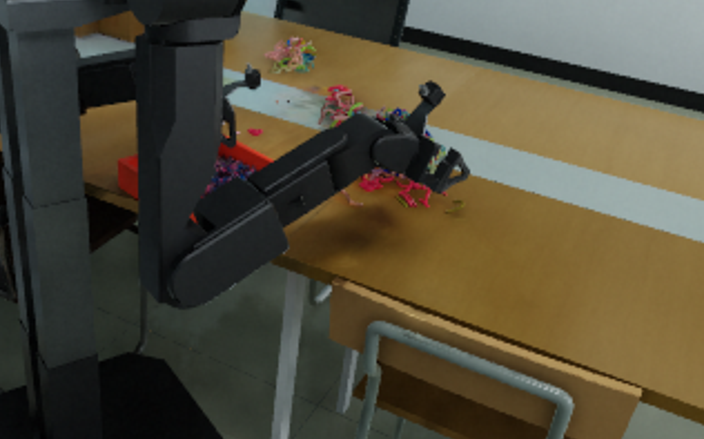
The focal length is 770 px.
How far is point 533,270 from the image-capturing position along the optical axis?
132.4cm

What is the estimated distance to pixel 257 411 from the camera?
1962mm

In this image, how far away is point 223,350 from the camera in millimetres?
2146

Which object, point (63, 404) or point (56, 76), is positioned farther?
point (63, 404)

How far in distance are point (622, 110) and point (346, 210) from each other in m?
1.007

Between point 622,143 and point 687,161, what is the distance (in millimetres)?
144

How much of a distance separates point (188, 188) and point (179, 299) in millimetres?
141

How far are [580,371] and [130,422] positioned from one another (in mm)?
905

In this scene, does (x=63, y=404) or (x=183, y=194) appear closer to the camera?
(x=183, y=194)

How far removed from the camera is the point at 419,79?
211.4 cm

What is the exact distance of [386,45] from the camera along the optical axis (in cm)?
234.7

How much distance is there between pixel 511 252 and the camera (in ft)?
4.482

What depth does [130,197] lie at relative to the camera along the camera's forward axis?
4.488ft

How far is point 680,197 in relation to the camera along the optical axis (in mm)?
1651

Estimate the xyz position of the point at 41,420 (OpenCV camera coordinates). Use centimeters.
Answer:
(-54.1, 34.7, 129.8)

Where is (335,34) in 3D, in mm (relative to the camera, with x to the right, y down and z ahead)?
(-59, -570, 2389)

